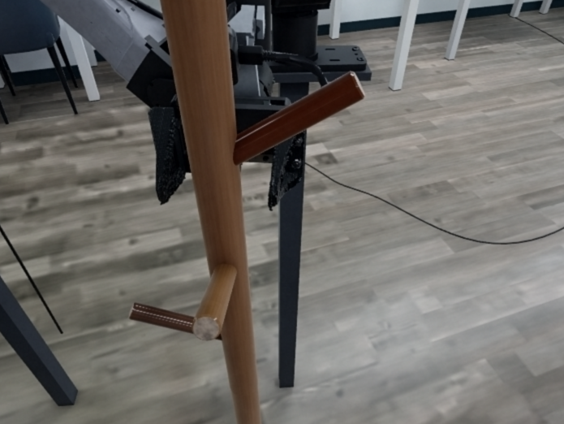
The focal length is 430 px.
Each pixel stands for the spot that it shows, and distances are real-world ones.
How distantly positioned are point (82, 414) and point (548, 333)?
4.720ft

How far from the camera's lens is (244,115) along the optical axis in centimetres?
35.1

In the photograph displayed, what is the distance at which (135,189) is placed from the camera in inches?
75.24

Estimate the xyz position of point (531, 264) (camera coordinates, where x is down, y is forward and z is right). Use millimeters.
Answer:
(197, 1585, 942)

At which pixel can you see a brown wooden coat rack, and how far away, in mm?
(204, 54), 221 mm

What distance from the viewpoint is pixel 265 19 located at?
1.275 feet

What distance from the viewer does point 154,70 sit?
0.42 meters

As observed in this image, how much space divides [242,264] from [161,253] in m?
1.35

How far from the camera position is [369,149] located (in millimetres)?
2167

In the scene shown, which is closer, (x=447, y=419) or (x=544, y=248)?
(x=447, y=419)

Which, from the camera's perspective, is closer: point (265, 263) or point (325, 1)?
point (325, 1)

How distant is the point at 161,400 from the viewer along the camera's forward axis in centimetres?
120.1

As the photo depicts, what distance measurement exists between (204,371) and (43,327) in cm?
55.8

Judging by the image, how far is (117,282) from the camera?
151.7 cm

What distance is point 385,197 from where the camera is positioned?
1876mm

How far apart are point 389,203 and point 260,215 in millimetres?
562

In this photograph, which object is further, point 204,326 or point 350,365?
point 350,365

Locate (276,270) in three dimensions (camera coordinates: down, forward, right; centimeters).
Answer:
(21.4, 156.1, -2.0)
